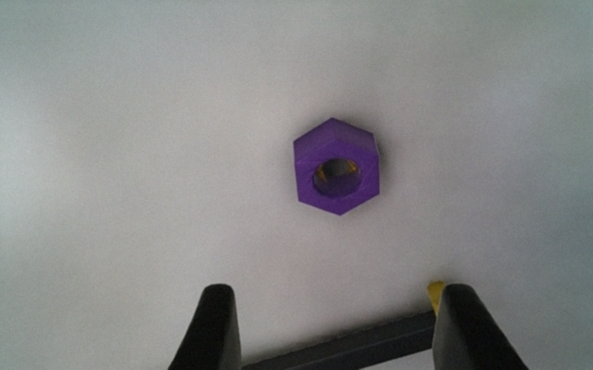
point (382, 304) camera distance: 0.207 m
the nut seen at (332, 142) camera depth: 0.156 m
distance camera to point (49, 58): 0.153 m
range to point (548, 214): 0.187 m
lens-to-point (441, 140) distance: 0.170 m
